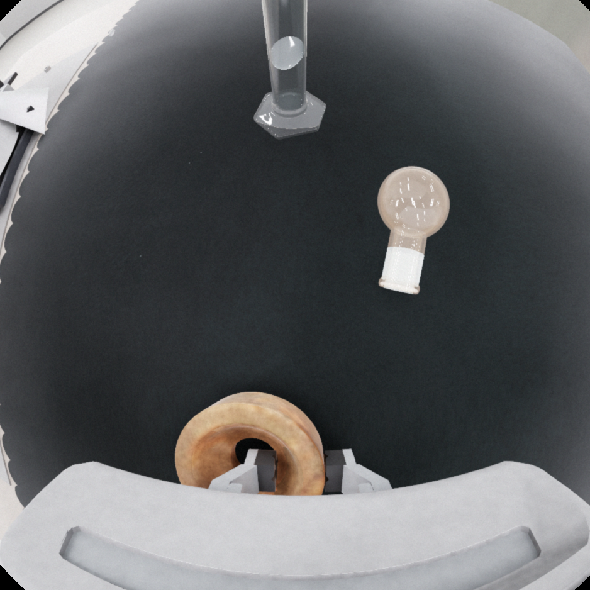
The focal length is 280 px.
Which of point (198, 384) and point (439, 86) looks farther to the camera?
point (439, 86)

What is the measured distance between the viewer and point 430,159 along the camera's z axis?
19.6 centimetres

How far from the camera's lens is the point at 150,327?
7.09 inches

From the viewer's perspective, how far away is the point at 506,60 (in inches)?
8.95

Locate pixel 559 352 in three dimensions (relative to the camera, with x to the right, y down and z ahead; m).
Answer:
(0.239, 0.053, 0.168)

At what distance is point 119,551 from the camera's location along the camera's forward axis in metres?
0.045

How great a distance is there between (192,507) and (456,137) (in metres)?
0.314

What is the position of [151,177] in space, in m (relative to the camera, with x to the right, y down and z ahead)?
(-0.120, -0.098, 0.199)

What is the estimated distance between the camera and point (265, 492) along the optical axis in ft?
0.418

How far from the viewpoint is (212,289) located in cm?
18.3

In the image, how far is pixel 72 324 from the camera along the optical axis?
0.597ft

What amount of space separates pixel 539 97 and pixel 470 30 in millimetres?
164

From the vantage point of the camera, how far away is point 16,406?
0.560 ft

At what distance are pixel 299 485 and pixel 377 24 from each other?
18.82 inches

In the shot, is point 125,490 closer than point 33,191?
Yes

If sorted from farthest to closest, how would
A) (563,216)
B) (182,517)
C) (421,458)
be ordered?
(563,216) → (421,458) → (182,517)

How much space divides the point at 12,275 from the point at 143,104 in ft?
0.766

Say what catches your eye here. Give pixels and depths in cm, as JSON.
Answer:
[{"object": "round bottom flask", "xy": [406, 189], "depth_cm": 14.4}, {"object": "graduated cylinder", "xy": [289, 0], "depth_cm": 9.0}]
